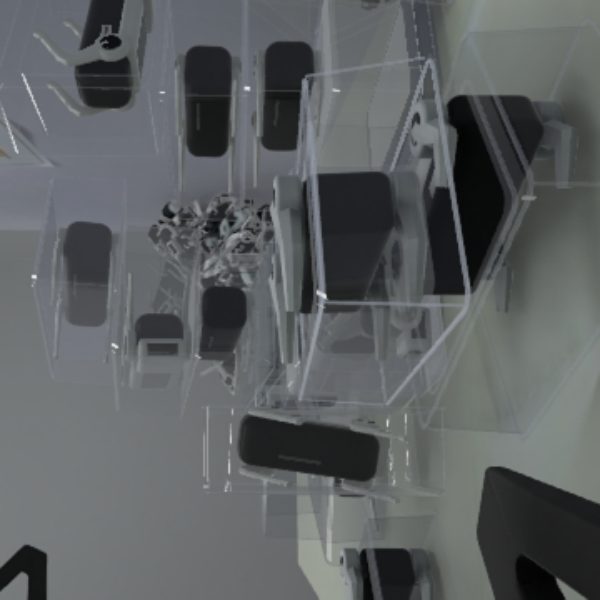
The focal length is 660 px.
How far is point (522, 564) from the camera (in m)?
0.097
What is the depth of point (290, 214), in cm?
27.1
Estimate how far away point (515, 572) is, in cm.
9.7
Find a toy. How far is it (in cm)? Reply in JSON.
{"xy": [372, 455], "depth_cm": 43.7}
